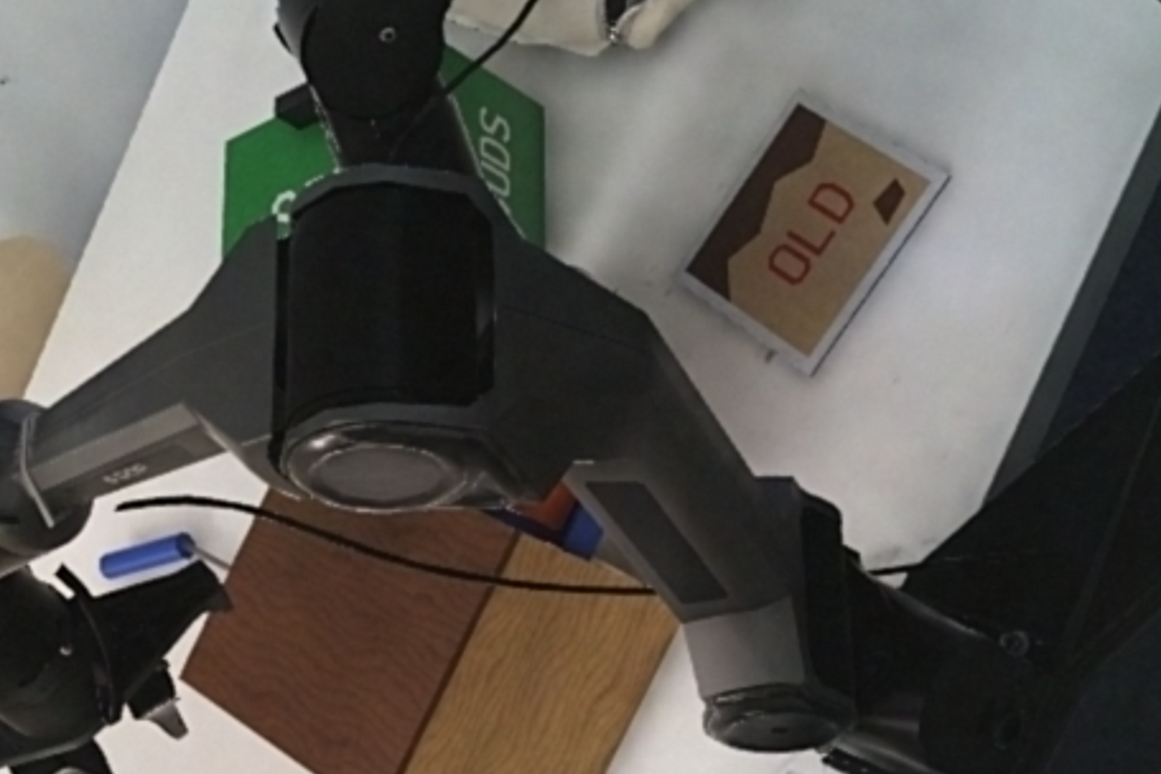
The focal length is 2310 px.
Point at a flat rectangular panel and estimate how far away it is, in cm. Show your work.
Position in the image: (838, 240)
Endpoints: (742, 328), (874, 132)
Size in the image = √((874 - 742)² + (328 - 132)²) = 236 px
True size ≈ 11.5 cm
Depth = focal length · true size / size in the image = 2310 · 11.5 / 236 = 112.6 cm
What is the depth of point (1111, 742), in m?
1.796
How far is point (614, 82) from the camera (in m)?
1.289
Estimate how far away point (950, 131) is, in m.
1.124
